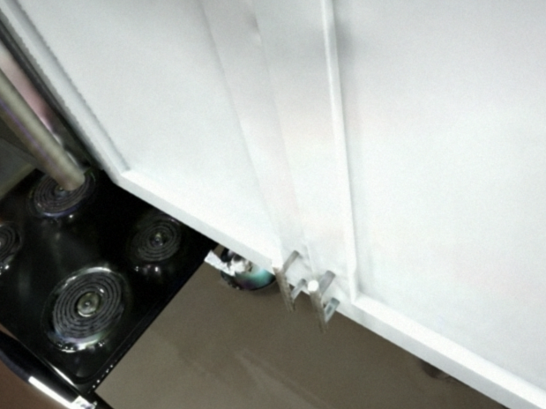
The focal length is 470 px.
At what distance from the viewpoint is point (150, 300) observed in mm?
1253

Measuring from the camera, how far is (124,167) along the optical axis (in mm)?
828

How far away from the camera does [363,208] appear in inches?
17.77

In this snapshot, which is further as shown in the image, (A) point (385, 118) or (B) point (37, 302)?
(B) point (37, 302)

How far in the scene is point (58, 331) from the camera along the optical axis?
4.147ft

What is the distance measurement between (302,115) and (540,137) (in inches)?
6.75

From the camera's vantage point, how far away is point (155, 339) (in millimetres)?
1185

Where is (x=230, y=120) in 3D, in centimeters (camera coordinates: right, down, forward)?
(-4.3, -8.5, 48.1)

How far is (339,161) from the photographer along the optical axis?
1.298ft

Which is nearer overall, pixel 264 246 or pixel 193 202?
pixel 264 246

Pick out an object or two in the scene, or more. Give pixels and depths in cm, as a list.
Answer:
- cabinet door (197,65): 44.2 cm

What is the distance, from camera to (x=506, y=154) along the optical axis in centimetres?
29.6

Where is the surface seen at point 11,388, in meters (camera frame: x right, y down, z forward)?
(-1.179, 0.829, 2.171)

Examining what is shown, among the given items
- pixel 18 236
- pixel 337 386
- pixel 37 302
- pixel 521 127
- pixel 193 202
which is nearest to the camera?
pixel 521 127

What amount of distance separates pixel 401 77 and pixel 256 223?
39.0 centimetres

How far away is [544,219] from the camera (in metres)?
0.318

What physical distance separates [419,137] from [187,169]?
40.0 cm

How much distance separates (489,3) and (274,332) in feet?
3.285
